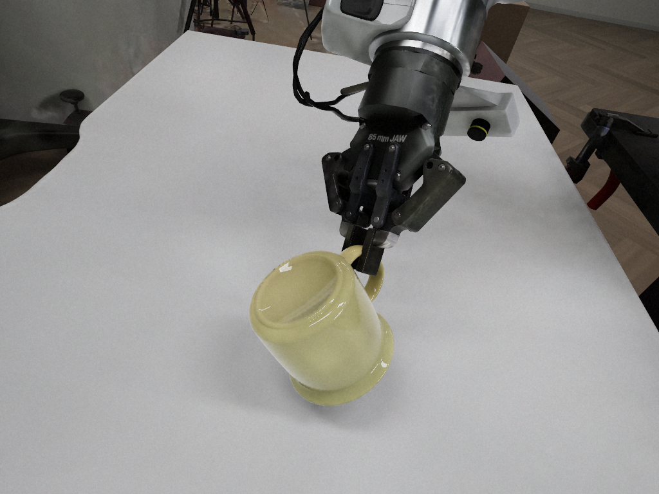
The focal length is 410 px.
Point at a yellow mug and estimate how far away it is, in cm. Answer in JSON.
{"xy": [315, 334], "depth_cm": 27.0}
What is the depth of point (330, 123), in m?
0.733
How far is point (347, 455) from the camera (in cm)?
33.4
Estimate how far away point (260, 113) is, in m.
0.728
